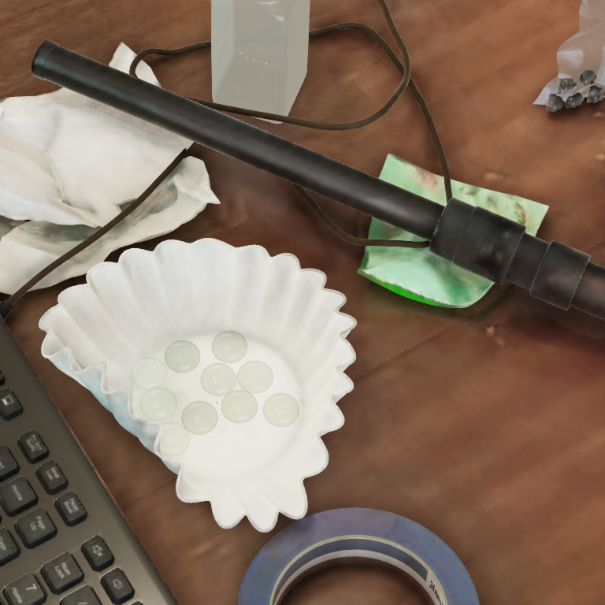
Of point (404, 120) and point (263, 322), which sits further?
point (404, 120)

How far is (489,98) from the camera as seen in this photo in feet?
3.532

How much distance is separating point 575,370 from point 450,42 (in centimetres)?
22.2

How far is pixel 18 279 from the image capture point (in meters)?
0.989

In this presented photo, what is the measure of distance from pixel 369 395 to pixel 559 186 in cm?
16.8

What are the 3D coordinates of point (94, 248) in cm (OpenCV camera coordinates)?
(-10.7, -2.8, 100.1)

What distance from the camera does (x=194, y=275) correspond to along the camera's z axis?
96.1cm

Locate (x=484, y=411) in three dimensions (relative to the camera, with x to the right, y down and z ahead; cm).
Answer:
(8.9, 5.4, 96.5)

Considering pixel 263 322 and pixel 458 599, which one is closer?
pixel 458 599

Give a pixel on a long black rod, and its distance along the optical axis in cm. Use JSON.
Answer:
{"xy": [492, 254], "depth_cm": 96.1}

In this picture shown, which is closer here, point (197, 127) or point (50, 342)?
point (50, 342)

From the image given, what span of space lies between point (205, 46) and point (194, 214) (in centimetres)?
13.0

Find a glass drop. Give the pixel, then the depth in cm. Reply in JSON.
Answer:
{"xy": [216, 379], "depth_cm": 95.7}

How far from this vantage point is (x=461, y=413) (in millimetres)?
964

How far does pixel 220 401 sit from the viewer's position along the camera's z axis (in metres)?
0.962

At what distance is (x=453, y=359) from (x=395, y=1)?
24.1 centimetres

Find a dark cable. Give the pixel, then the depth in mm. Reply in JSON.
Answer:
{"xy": [404, 83], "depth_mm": 1009}

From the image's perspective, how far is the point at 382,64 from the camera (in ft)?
3.568

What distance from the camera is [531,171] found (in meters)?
1.049

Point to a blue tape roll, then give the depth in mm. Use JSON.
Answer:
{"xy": [404, 535], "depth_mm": 895}

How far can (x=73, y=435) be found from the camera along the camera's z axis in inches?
36.44
